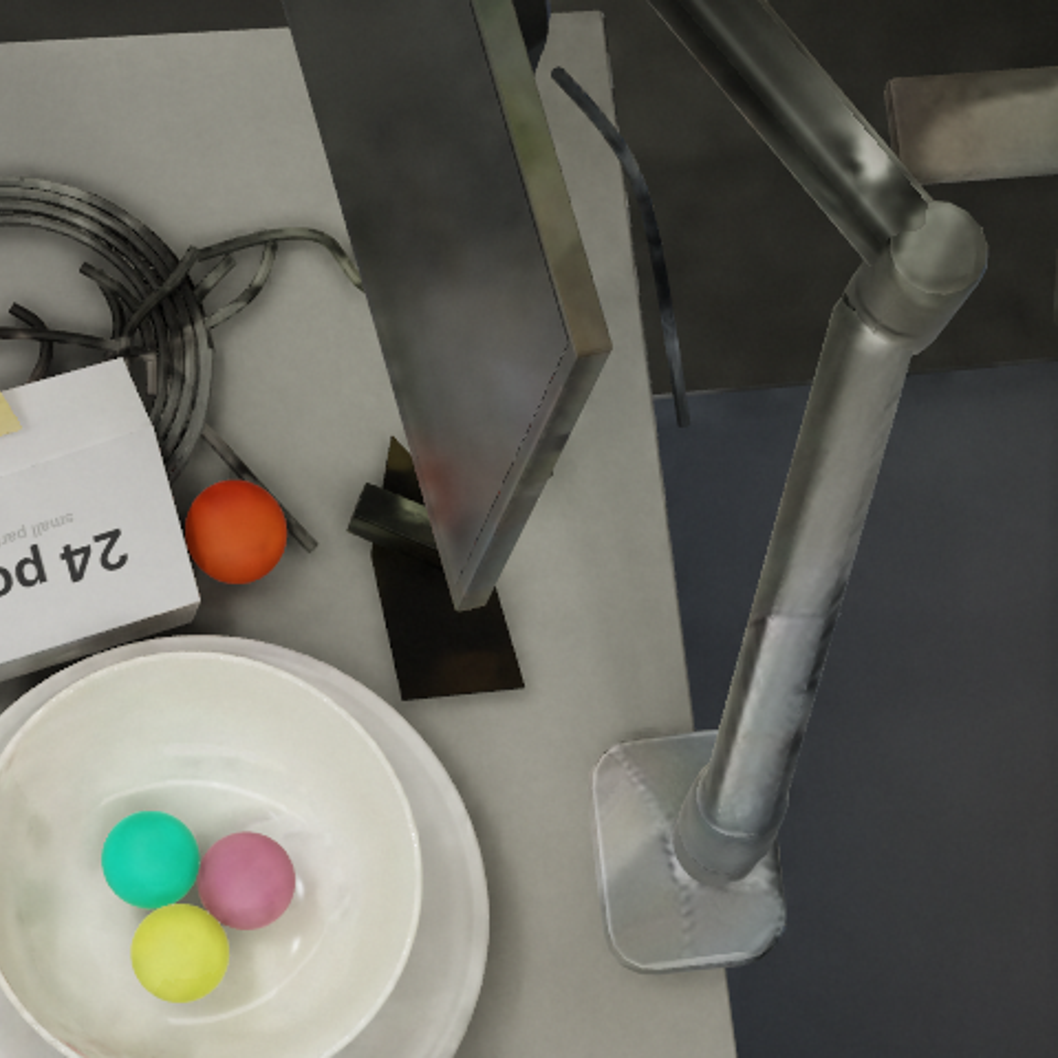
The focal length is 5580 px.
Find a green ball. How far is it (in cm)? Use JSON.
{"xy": [142, 869], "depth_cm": 220.2}
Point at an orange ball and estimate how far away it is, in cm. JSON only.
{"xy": [239, 521], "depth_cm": 227.1}
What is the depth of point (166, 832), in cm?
220.7
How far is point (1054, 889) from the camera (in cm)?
259.2
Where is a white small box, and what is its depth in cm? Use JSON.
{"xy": [58, 486], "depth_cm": 226.1}
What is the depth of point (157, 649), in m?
2.252
